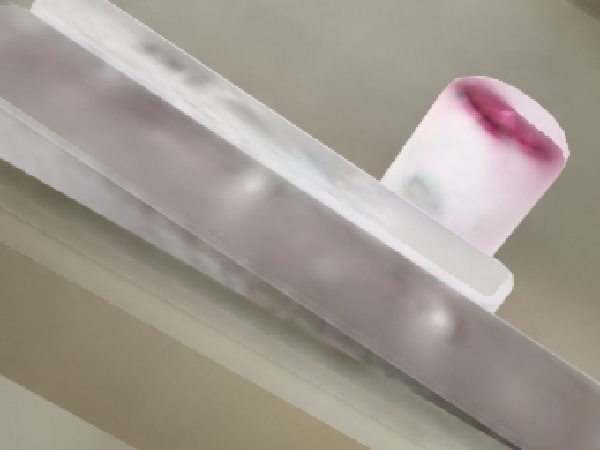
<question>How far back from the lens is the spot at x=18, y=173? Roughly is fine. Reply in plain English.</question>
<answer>The camera is separated from the spot at x=18, y=173 by 13 cm.</answer>
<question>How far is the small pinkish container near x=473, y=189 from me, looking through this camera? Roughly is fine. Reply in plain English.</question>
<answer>The small pinkish container near x=473, y=189 sits 18 cm from the camera.</answer>
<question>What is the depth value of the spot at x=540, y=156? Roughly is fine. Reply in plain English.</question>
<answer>The spot at x=540, y=156 sits 18 cm from the camera.</answer>
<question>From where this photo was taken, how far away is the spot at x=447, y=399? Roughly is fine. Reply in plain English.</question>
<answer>The spot at x=447, y=399 appears at a camera distance of 15 cm.</answer>
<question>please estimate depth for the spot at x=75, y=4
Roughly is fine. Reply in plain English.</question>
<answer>The depth at the spot at x=75, y=4 is 18 cm.</answer>
